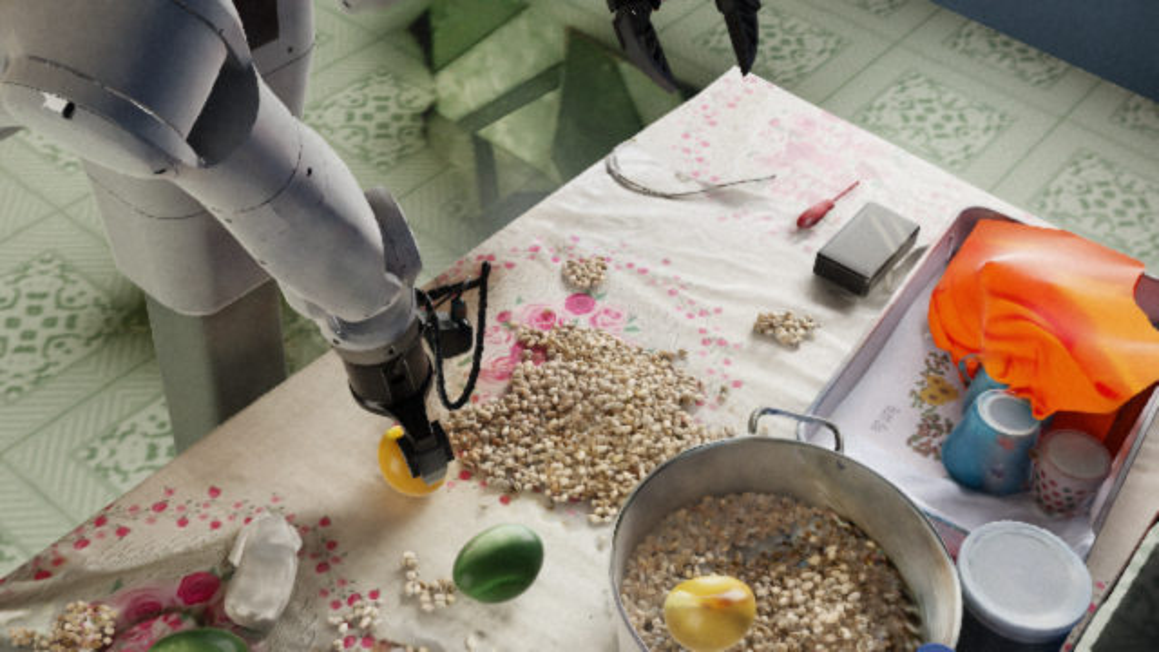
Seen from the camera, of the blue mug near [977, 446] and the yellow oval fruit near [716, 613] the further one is the blue mug.
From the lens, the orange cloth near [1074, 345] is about 4 feet away.
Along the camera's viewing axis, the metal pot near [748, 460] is 4 feet out.
